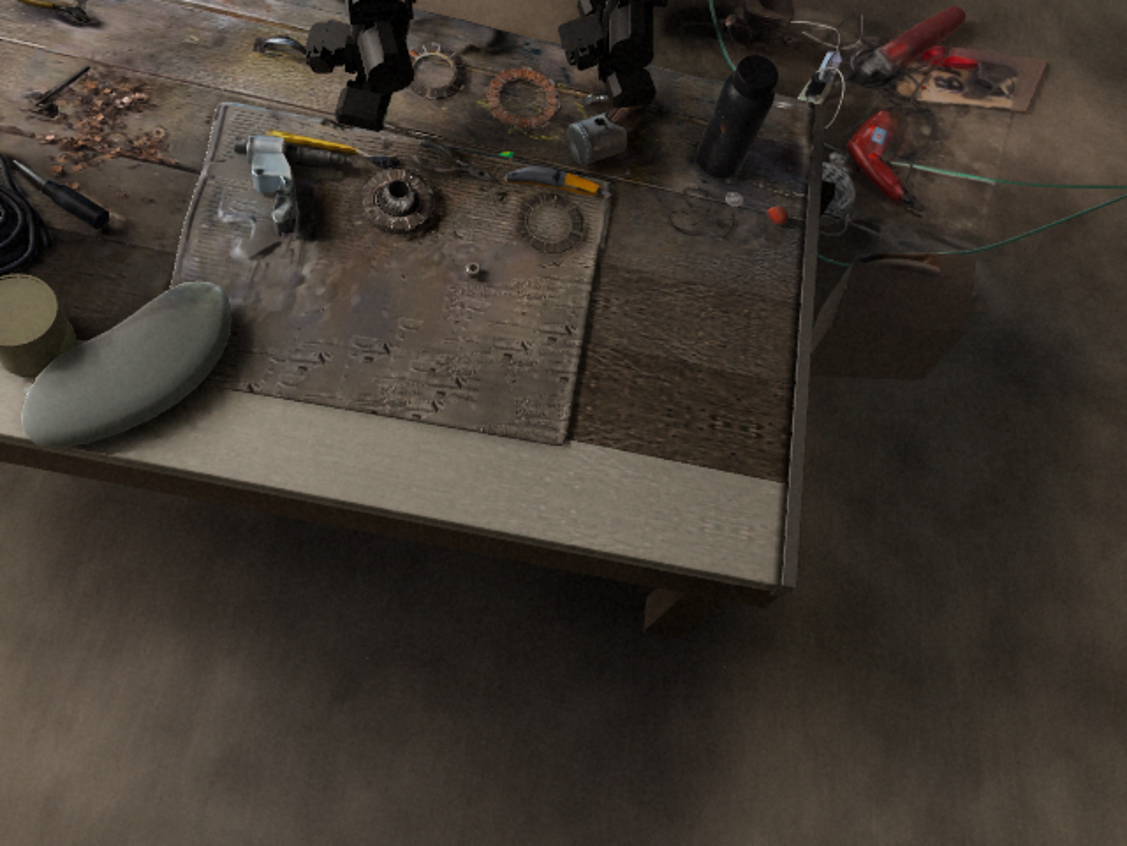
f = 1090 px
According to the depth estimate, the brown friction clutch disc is 5 feet from the camera.
